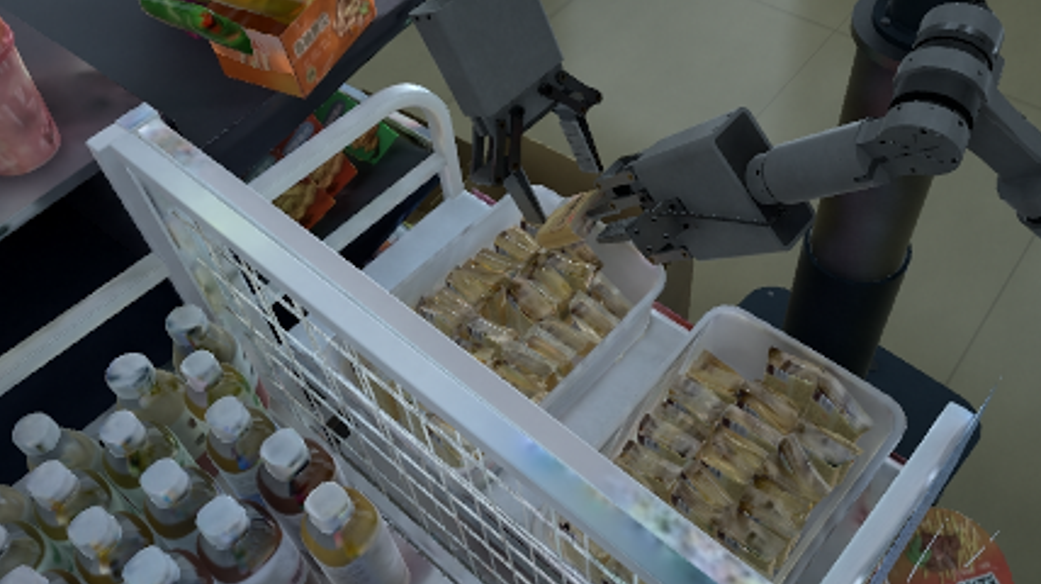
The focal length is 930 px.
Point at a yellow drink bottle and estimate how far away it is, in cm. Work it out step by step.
Pixel: (339, 551)
Endpoints: (323, 569), (386, 524)
Apparent size = √((386 - 323)² + (569 - 524)²) = 77 px
Physical size ≈ 5.8 cm
Distance = focal length · physical size / apparent size = 930 · 5.8 / 77 = 70.1 cm
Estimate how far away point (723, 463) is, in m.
0.835
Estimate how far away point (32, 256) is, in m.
1.084
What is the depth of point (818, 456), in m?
0.833
